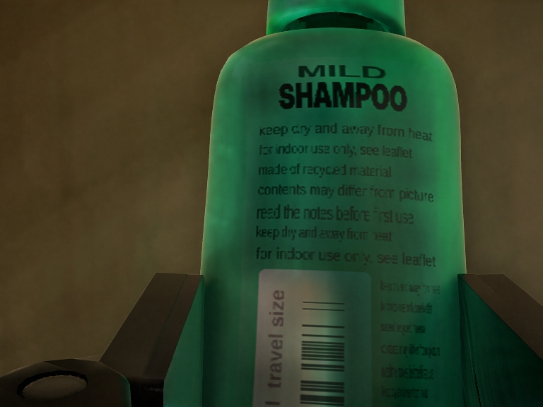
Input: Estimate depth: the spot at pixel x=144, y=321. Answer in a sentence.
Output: I'd say 7.3 cm.
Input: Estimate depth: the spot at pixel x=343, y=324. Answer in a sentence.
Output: I'd say 8.7 cm.
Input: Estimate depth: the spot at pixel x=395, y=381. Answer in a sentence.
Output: I'd say 8.6 cm.
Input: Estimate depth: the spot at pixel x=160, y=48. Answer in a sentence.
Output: I'd say 17.4 cm.
